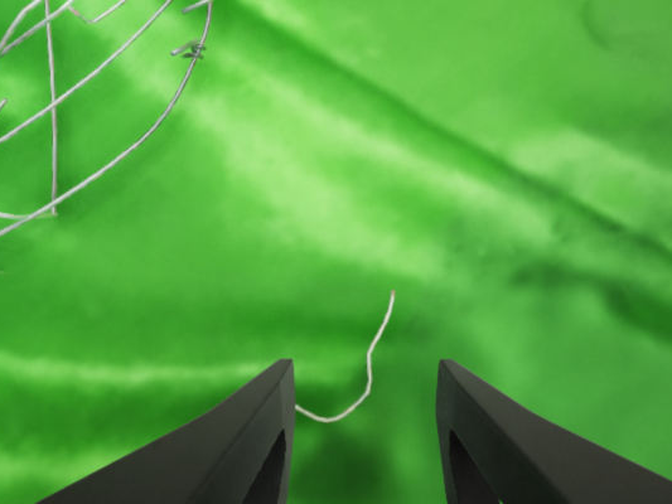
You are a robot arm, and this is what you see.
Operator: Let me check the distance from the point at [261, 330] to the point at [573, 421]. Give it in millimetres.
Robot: roughly 89 mm
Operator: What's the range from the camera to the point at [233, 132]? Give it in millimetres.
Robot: roughly 152 mm
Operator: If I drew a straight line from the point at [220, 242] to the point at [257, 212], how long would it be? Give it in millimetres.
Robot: roughly 14 mm
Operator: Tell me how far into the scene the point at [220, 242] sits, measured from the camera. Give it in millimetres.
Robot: roughly 144 mm
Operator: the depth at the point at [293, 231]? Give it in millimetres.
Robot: roughly 143 mm
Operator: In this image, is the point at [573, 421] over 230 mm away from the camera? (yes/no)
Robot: no
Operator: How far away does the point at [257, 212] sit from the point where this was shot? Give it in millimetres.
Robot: roughly 145 mm
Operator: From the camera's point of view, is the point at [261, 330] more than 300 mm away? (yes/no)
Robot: no
